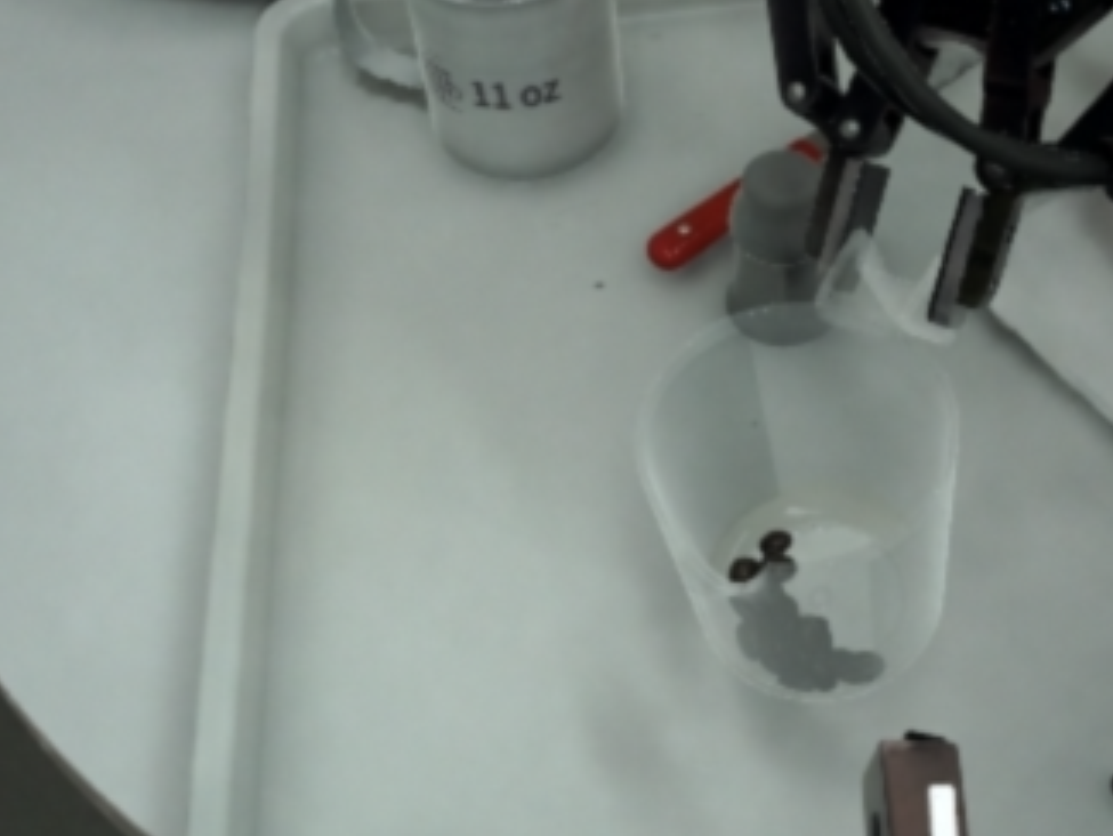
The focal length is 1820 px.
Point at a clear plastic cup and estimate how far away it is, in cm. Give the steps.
Position in the image: (854, 402)
Opposite edges: (796, 302), (796, 698)
Span in pixels = 698 - 302 = 396 px
True span ≈ 10.6 cm
Depth = focal length × true span / span in pixels = 1820 × 10.6 / 396 = 48.7 cm
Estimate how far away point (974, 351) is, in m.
0.67
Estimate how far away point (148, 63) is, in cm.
81.2
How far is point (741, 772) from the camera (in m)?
0.56
